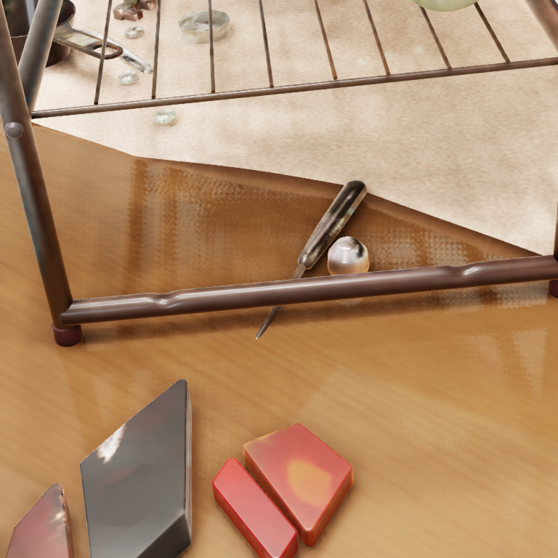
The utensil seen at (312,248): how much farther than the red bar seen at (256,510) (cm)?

about 16.7 cm

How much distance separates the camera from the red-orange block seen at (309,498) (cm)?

about 50.0 cm

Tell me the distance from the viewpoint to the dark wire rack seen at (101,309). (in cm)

about 60.8 cm

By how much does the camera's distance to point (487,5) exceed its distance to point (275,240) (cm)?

about 26.3 cm

